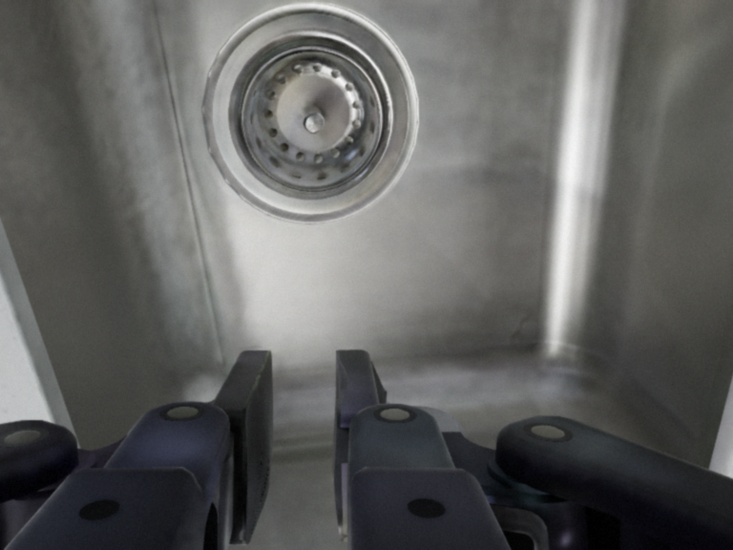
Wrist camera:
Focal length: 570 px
| width (the sink drain strainer seen at (310, 118)) | 81 millimeters |
| camera depth of the sink drain strainer seen at (310, 118) | 326 millimeters |
